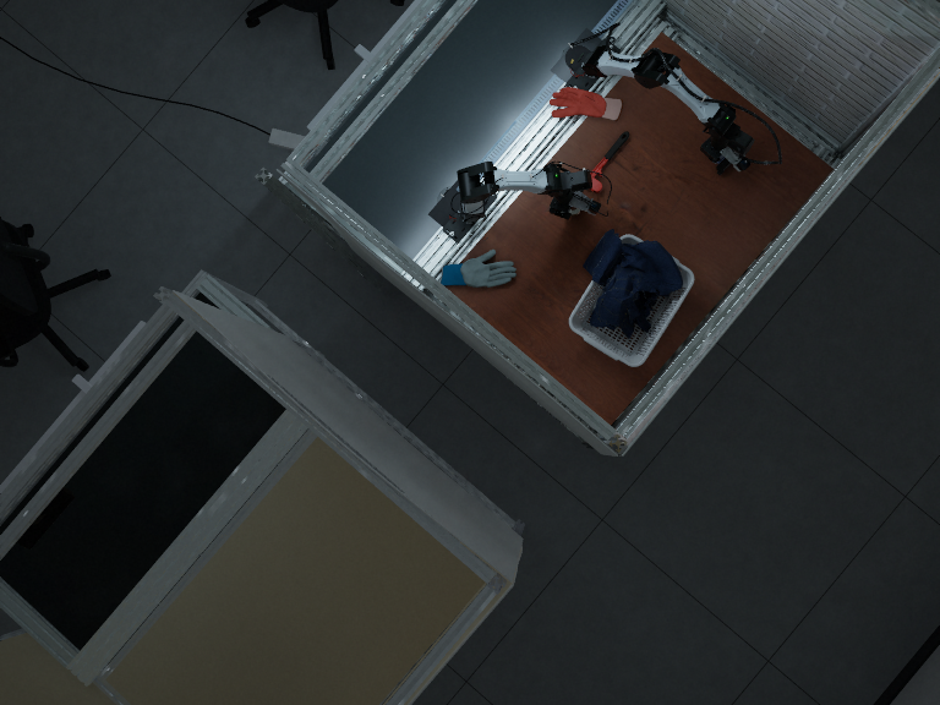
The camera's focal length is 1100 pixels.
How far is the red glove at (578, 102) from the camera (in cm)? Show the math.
True size ≈ 23.4 cm
Edge pixels: (549, 101), (622, 105)
Size in pixels = √((622 − 549)² + (105 − 101)²) = 73 px
Distance from the camera = focal length × true size / size in pixels = 1100 × 23.4 / 73 = 352.6 cm
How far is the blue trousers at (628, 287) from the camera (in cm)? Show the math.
True size ≈ 28.1 cm
Edge pixels: (614, 329), (644, 241)
Size in pixels = √((644 − 614)² + (329 − 241)²) = 93 px
Distance from the camera = focal length × true size / size in pixels = 1100 × 28.1 / 93 = 332.4 cm
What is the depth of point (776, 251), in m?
2.460
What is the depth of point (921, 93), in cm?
250.6
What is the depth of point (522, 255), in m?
3.501
